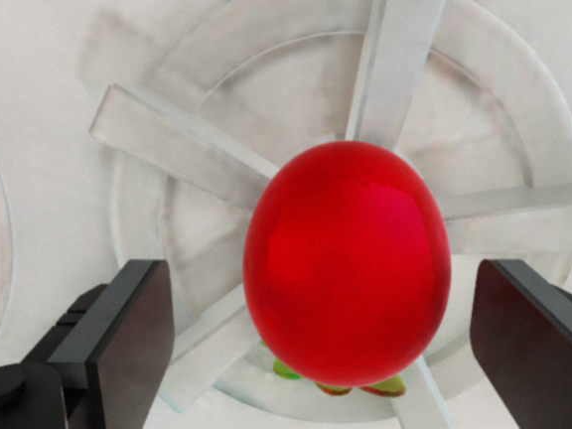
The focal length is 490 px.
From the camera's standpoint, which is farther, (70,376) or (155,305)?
(155,305)

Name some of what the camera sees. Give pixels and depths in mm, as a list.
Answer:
- red toy strawberry [323,266]: 91 mm

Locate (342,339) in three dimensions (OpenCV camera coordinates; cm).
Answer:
(1.1, 2.4, 9.3)

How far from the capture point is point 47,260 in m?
0.149

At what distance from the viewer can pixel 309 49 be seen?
128mm

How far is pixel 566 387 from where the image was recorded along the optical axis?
2.68 inches

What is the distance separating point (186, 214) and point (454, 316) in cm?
8.7

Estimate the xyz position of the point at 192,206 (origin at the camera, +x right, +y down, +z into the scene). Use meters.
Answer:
(-0.027, -0.002, 0.142)

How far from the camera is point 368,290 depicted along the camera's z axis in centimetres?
9.0

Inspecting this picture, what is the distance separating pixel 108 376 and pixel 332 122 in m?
0.089

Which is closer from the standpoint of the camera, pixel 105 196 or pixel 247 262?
pixel 247 262

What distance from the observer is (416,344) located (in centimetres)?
9.9

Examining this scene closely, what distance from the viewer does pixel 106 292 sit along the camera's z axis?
3.22 inches

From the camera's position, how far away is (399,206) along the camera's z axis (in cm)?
9.3

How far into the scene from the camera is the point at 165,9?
0.127m

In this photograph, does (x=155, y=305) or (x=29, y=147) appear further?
(x=29, y=147)

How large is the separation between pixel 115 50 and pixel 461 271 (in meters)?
0.116
